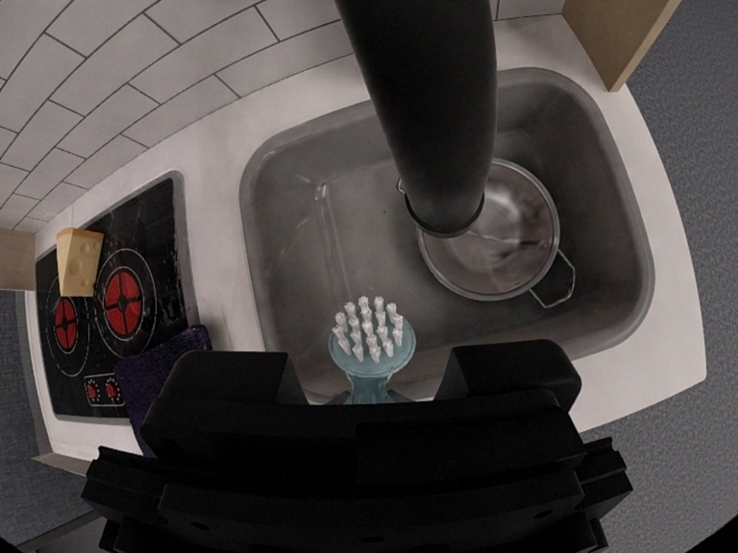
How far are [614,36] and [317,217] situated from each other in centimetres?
25.2

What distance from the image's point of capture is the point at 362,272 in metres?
0.265

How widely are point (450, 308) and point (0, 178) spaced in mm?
414

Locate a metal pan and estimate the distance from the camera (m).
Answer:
[491,257], 0.244 m

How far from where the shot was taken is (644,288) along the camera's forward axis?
0.516 ft

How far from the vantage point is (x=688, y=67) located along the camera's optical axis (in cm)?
66.3

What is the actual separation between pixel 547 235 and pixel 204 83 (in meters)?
0.262

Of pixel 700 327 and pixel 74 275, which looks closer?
pixel 700 327

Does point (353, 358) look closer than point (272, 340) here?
Yes

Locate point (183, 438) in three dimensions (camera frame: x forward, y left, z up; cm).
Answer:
(3.9, 2.5, -2.2)

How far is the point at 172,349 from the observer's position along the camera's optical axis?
0.664 ft

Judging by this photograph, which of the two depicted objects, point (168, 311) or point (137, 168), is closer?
point (168, 311)

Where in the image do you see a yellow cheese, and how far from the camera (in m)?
(78,247), 0.223 m

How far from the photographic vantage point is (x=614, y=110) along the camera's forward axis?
0.170m

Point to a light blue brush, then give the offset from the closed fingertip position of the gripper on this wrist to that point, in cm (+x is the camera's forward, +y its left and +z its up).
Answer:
(356, 341), offset (-0.7, 0.5, 2.9)

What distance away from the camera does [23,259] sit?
27.4 cm

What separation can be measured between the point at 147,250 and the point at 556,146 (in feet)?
1.043

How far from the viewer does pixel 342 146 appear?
0.755 feet

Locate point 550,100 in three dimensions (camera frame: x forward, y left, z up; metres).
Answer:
(0.192, -0.122, 0.119)

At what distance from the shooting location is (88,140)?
202 mm
